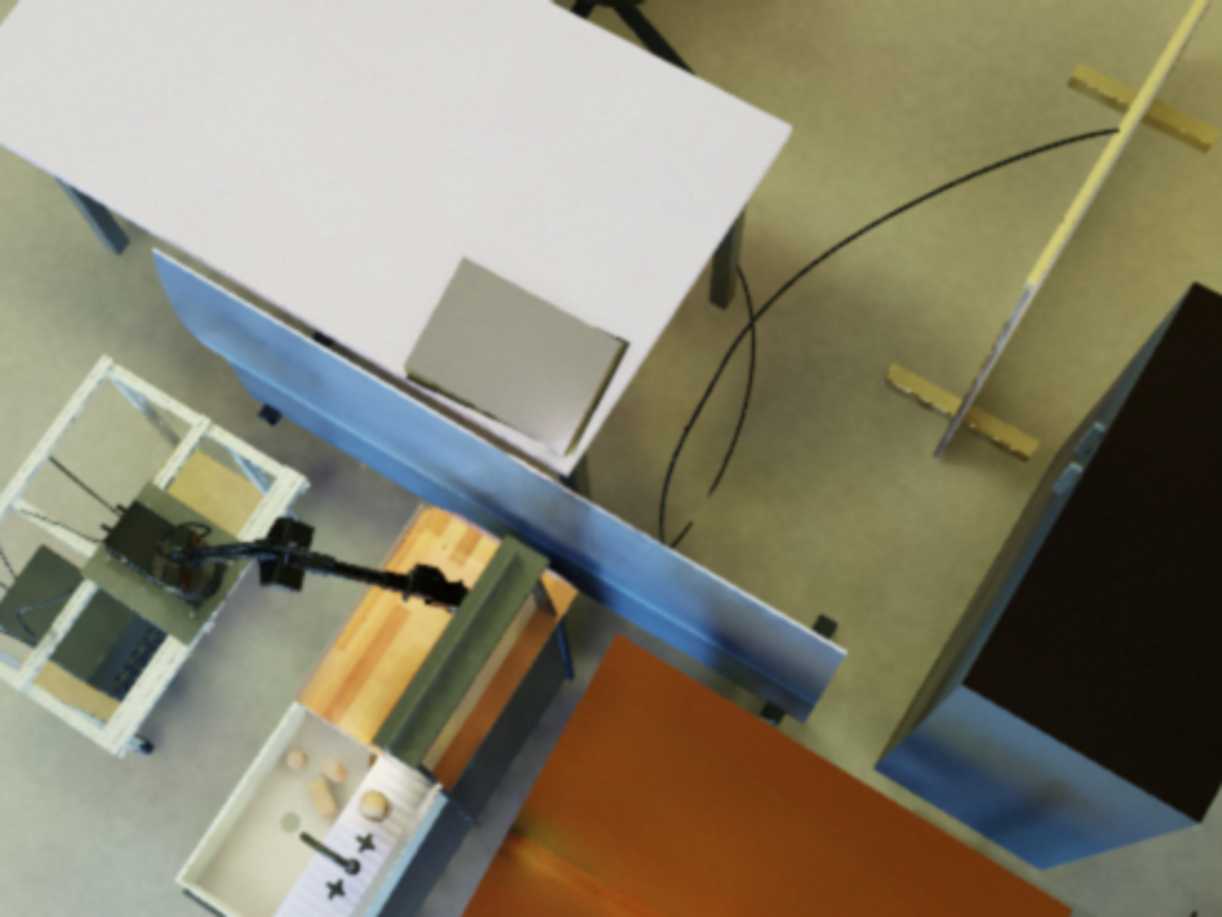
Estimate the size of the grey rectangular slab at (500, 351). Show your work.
Physical span: about 31.2 cm
Edges: (430, 314), (599, 403)
Span in pixels = sqrt((599 - 430)^2 + (403 - 314)^2) = 191 px
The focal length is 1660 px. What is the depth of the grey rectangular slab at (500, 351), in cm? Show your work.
Depth = focal length * physical span / span in pixels = 1660 * 31.2 / 191 = 271.2 cm
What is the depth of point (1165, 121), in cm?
340.0
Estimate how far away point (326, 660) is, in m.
2.715
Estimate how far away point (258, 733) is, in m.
3.238
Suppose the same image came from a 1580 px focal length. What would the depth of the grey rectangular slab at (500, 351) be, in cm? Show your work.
Depth = focal length * physical span / span in pixels = 1580 * 31.2 / 191 = 258.1 cm
